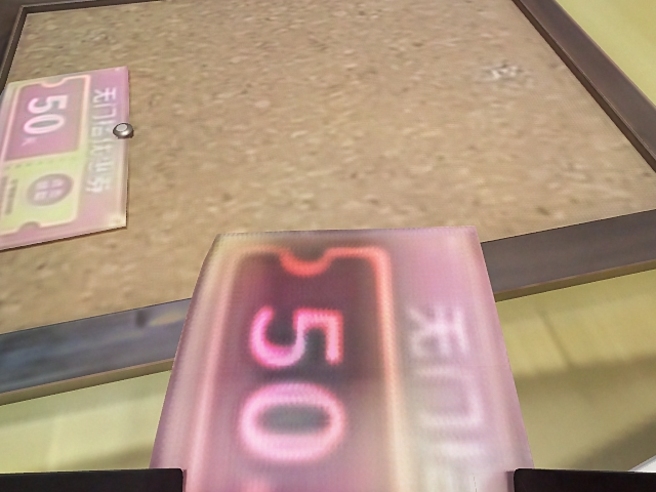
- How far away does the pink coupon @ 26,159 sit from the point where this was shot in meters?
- 0.22 metres
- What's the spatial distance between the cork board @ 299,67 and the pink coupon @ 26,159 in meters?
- 0.16 metres
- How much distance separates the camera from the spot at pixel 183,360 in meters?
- 0.09 metres
